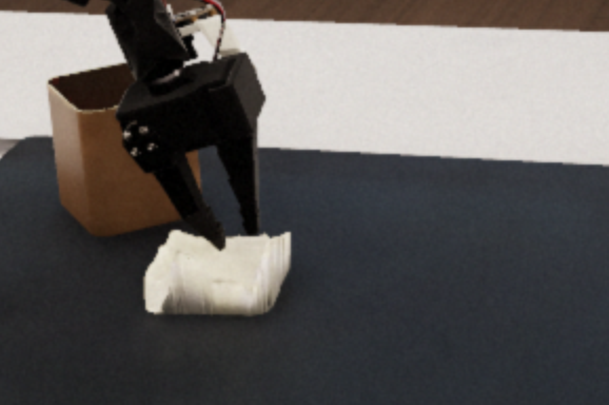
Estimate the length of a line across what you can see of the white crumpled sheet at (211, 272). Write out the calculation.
Physical size ≈ 7.8 cm
Edges: (147, 271), (286, 274)
Apparent size = √((286 - 147)² + (274 - 271)²) = 139 px
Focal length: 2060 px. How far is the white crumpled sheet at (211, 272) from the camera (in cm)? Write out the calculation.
Depth = focal length · physical size / apparent size = 2060 · 7.8 / 139 = 115.6 cm
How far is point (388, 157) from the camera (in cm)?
132.9
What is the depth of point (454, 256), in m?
1.180
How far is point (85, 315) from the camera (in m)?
1.149
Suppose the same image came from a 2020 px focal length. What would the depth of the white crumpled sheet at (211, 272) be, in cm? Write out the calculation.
Depth = focal length · physical size / apparent size = 2020 · 7.8 / 139 = 113.4 cm
